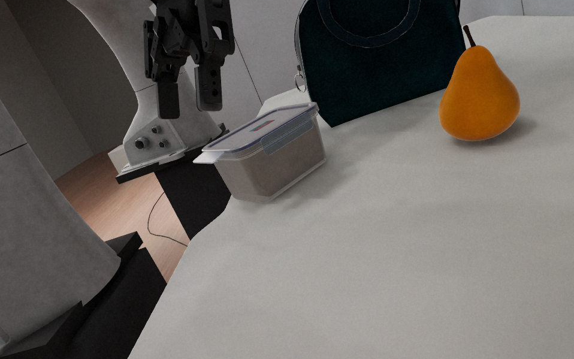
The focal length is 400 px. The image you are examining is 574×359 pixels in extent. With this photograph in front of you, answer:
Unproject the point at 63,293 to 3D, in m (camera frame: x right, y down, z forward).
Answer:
(-0.189, 0.097, 0.333)

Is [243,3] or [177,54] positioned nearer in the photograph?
[177,54]

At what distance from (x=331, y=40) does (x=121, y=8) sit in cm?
38.2

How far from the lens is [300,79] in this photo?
191.6 cm

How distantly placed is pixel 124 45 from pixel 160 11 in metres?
0.379

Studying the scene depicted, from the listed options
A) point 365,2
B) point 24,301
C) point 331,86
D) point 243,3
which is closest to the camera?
point 24,301

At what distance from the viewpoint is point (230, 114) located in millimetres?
2011

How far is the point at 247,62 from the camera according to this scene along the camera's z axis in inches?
74.68

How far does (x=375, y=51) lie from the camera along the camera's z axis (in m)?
0.541

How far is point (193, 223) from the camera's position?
0.840 m

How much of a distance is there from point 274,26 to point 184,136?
1234 mm

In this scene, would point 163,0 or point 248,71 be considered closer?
point 163,0

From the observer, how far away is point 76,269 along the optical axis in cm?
34.6

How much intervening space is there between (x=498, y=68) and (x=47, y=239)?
412 millimetres

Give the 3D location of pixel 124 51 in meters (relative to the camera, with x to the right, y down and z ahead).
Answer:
(-0.298, -0.234, 0.726)

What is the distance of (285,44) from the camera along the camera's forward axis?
1856 mm

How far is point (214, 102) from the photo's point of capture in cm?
34.5
